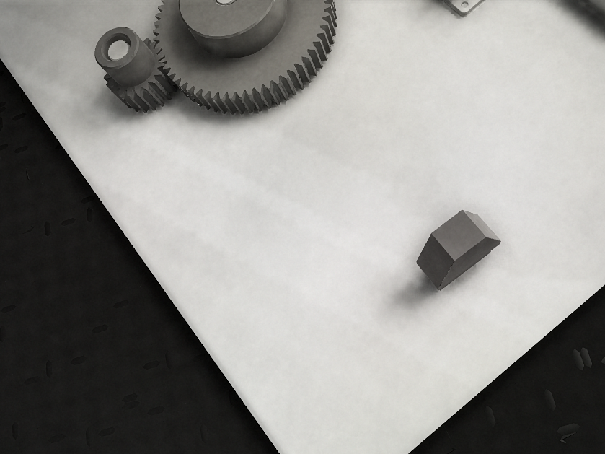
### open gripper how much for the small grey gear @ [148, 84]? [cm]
2.3cm

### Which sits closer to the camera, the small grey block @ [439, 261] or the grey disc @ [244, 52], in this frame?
the small grey block

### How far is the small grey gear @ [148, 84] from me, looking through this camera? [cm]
18.3cm

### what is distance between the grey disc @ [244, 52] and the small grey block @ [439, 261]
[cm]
9.7cm

